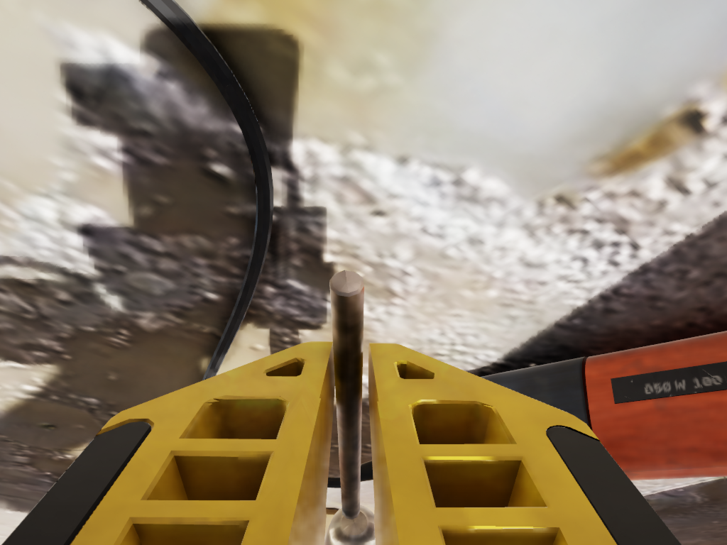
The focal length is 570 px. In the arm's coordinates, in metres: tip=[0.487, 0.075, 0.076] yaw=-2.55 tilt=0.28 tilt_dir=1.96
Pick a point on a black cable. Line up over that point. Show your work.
Black cable: pixel (219, 76)
Where the gripper would land: (374, 36)
Gap right in the image ≈ -0.044 m
Gap up in the image ≈ -0.010 m
Image right, in the arm's axes = (cos(yaw), sin(yaw)) = (cos(-2.55), sin(-2.55)) = (-0.830, -0.558)
Image up, in the arm's axes = (-sin(yaw), cos(yaw)) = (0.558, -0.830)
Move = gap right * image right + gap up * image up = -0.044 * (-0.830, -0.558) + (-0.010) * (0.558, -0.830) = (0.031, 0.033) m
New position = tip + move = (0.487, 0.075) + (0.031, 0.033) = (0.518, 0.108) m
Length of the move = sqrt(0.031^2 + 0.033^2) = 0.045 m
Already lined up (within 0.02 m)? 0.045 >= 0.02, so no
